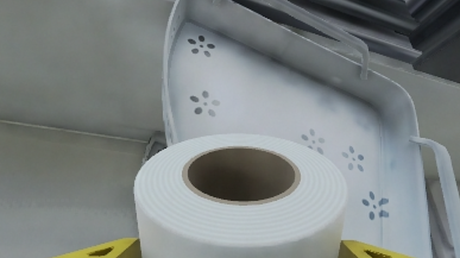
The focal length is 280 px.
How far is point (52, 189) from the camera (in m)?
0.407
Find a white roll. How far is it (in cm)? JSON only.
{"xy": [254, 213], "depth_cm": 6.7}
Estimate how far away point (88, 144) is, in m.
0.453
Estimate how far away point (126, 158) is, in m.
0.464
